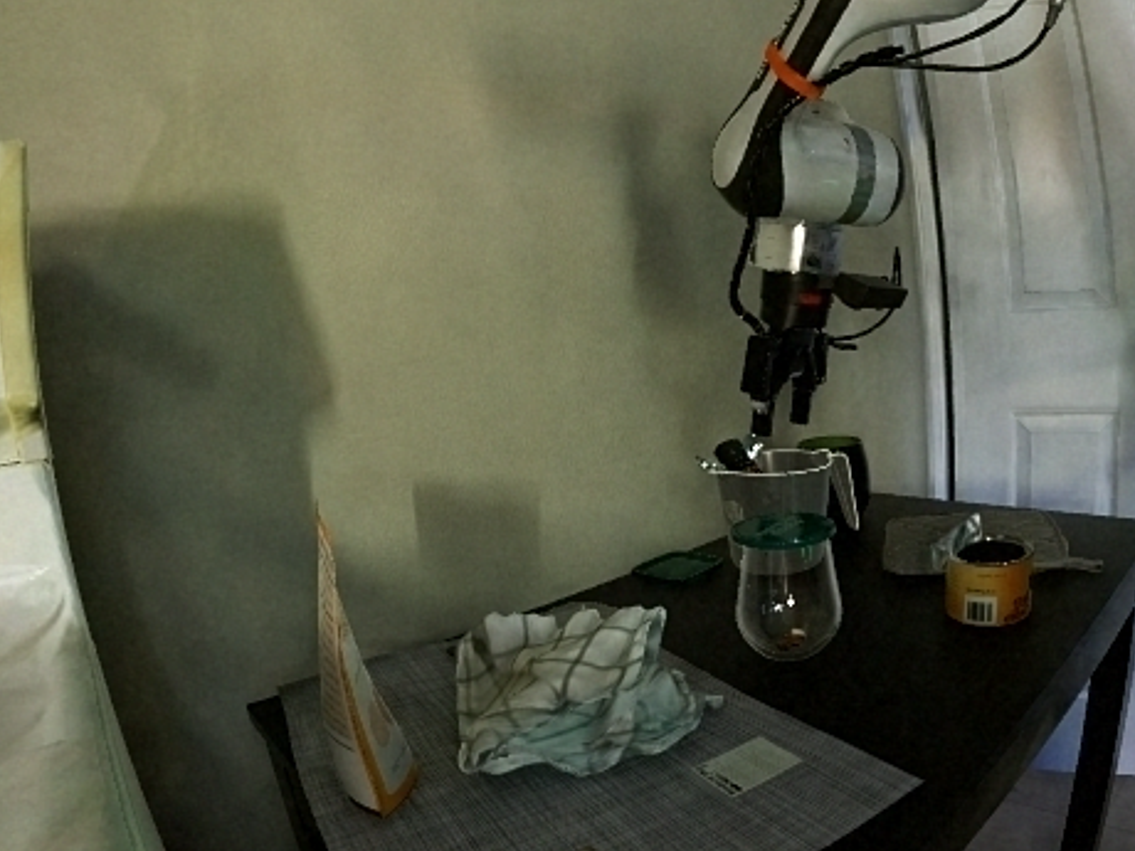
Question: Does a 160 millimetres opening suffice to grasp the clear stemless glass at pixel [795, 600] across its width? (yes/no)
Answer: Yes

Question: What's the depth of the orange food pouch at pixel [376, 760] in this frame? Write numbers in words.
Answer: Four hundred forty-three millimetres

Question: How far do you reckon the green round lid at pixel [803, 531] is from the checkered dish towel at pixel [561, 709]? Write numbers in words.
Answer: Two hundred forty-five millimetres

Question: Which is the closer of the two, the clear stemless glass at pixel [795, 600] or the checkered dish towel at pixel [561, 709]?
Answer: The checkered dish towel

